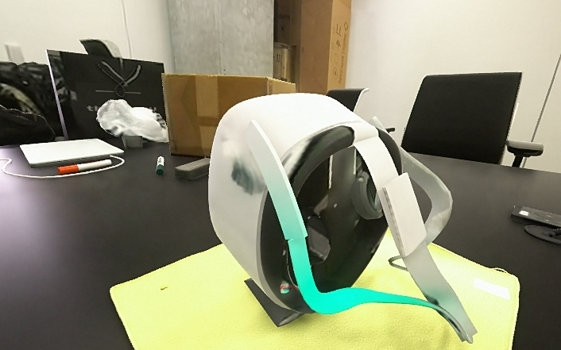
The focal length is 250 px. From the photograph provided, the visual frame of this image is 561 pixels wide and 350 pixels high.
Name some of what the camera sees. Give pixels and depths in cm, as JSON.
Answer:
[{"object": "white plastic bag", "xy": [147, 127], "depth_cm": 98.0}, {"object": "grey eraser", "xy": [203, 170], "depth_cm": 66.6}, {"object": "white laptop", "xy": [56, 151], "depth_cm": 82.0}, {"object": "vr headset", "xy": [272, 179], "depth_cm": 16.4}]

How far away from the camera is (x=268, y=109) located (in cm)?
21.2

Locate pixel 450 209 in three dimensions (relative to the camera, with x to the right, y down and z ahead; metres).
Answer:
(0.165, 0.033, 0.229)

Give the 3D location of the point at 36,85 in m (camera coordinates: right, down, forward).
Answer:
(-0.928, -0.346, 0.996)

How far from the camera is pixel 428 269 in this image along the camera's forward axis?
0.20 meters

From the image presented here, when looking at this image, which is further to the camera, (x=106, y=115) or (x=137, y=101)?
(x=137, y=101)

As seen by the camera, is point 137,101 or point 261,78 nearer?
point 261,78

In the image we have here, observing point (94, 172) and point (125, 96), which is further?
point (125, 96)

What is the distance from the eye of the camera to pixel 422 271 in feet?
0.66

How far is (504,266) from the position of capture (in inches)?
13.02

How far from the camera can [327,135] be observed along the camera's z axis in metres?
0.18

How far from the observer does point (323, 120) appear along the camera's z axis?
20.4 centimetres

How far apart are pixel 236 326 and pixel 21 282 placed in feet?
0.86

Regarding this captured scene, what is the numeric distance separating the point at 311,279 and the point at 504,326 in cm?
23.2

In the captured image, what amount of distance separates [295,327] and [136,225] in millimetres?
317

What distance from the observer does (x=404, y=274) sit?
310mm

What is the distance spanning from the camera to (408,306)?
0.26 metres

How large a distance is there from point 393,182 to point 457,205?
0.46 meters
